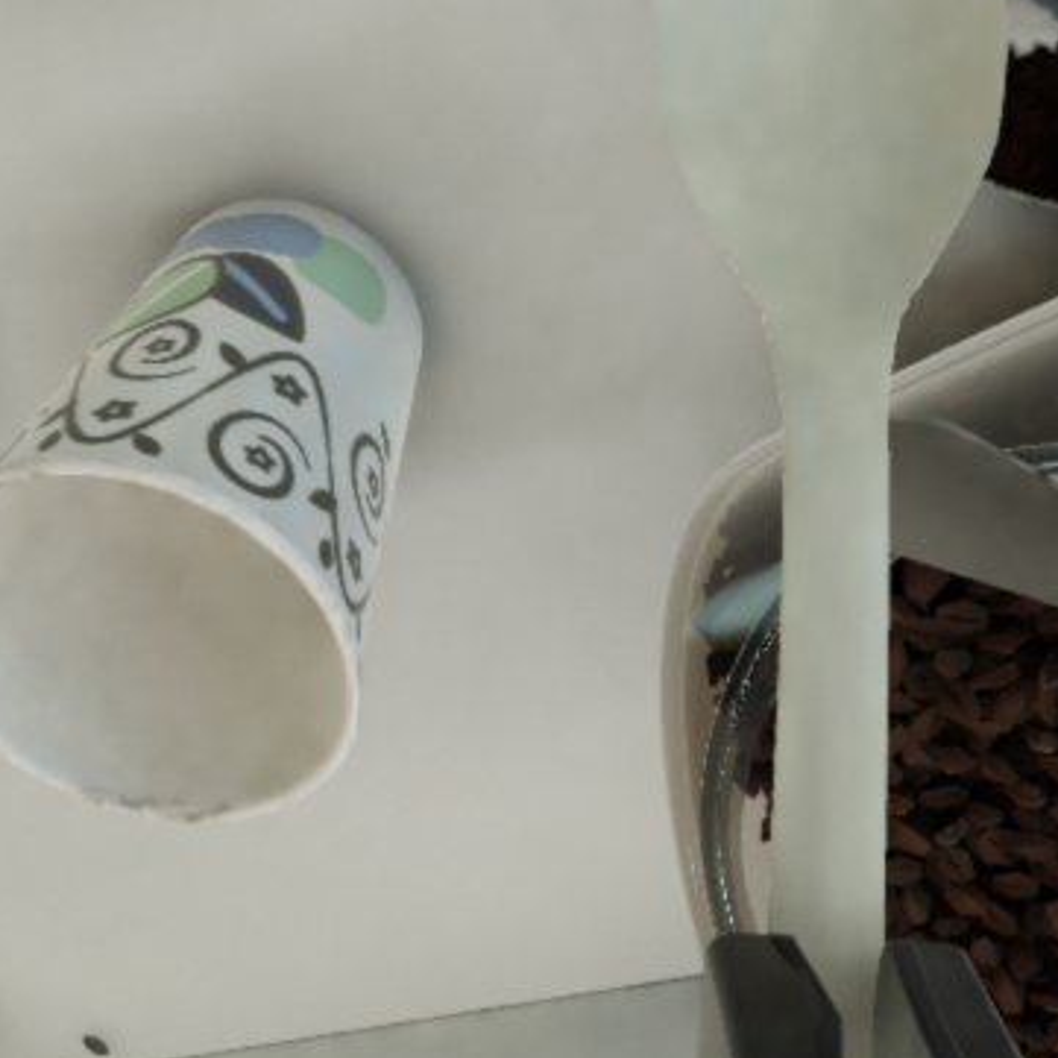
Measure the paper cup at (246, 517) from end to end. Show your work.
Actual size ≈ 12.8 cm
Edges: (20, 767), (421, 325)
Size in pixels = √((421 - 20)² + (767 - 325)²) = 597 px
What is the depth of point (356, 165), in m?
0.423
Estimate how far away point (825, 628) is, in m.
0.174
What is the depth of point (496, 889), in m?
0.584
